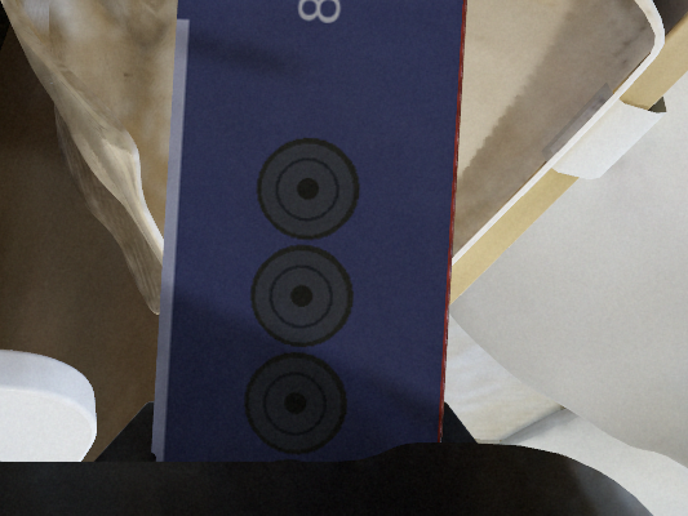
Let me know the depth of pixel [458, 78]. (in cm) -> approx. 13 cm
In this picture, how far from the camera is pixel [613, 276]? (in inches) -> approx. 34 in
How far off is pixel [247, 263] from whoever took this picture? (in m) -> approx. 0.14 m
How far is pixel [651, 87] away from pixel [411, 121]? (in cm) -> approx. 18 cm
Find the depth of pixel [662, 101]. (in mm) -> approx. 307 mm
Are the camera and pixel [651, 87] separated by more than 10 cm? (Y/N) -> Y
